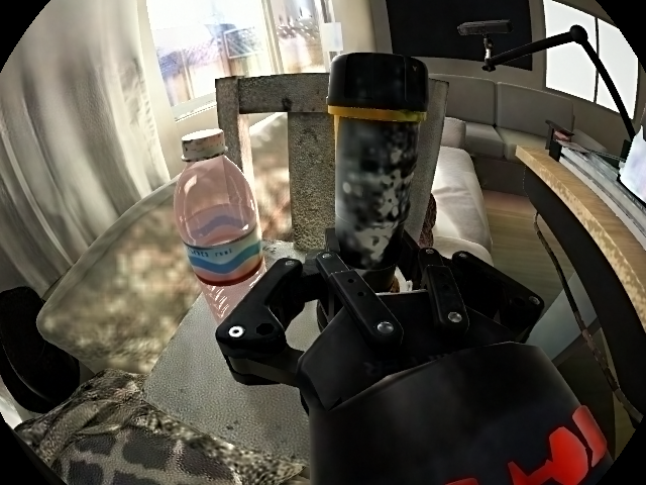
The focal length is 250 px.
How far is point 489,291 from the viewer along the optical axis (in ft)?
0.335

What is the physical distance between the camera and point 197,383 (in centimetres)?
19.4

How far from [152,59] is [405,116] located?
2.822 feet

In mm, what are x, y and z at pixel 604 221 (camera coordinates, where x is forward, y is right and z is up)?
(195, 403, 30)

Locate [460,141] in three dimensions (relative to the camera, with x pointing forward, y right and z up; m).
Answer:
(1.368, 0.890, 0.649)

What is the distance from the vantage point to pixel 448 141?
55.25 inches

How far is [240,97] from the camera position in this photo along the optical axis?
0.249 meters

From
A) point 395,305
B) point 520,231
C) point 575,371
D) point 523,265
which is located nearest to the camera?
point 395,305

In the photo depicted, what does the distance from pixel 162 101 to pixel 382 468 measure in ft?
2.952

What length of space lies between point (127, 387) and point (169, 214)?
0.331 meters

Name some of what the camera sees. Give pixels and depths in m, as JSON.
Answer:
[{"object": "clear plastic bottle", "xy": [207, 191], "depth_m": 0.137}]

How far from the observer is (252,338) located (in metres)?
0.074

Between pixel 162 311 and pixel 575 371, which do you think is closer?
pixel 162 311

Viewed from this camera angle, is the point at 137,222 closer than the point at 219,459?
No

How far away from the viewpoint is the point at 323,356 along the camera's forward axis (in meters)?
0.072

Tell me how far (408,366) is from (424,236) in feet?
1.960

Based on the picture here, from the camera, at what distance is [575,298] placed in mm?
321

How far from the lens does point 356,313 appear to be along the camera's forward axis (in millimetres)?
80
